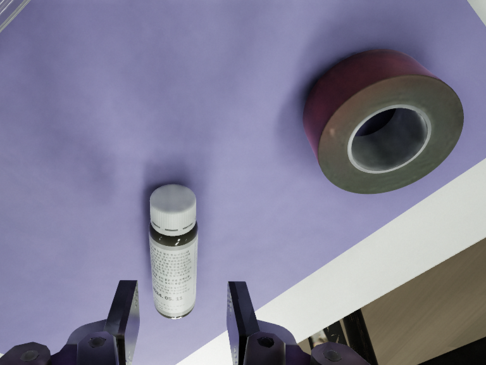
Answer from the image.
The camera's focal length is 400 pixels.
To reach the point at (49, 134), the hand has to go left.
In the wrist camera view, aligning the jaws with the white vial takes a move of 0.1 centimetres to the left and 3.0 centimetres up.
The gripper is lined up with the point at (9, 300) once it moves 10.7 centimetres to the left and 4.1 centimetres down.
Relative to the jaws and in their own frame, the point at (440, 73) is 10.4 centimetres to the right, 9.3 centimetres up and 1.5 centimetres forward.
The axial distance from the jaws to the white vial is 1.4 centimetres.
From where the picture was taken, the point at (49, 134) is about 17.4 centimetres away.
